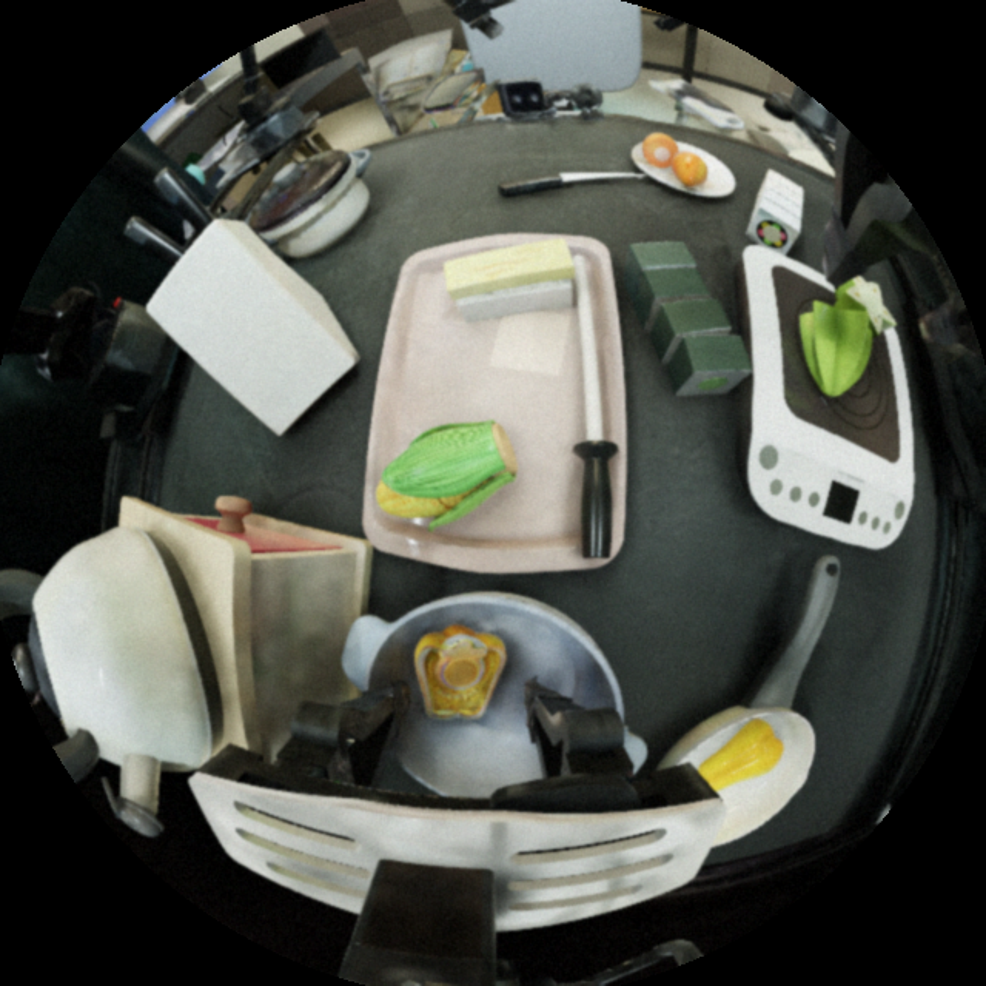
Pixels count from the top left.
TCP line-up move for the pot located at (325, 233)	left 13.7 cm, up 34.3 cm
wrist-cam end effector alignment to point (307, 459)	left 12.1 cm, up 13.4 cm
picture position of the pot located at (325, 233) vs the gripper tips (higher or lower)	higher
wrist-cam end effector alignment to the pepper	left 0.6 cm, down 0.3 cm
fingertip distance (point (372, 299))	27.5 cm
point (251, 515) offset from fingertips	left 17.0 cm, up 9.3 cm, forward 4.7 cm
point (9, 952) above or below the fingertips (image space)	below
